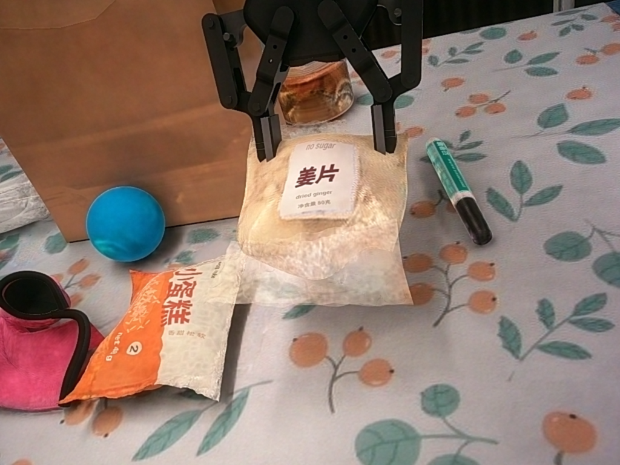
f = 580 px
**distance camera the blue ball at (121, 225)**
455 mm or so.

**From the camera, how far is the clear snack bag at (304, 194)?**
328 mm.

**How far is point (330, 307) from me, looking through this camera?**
It's about 395 mm away.

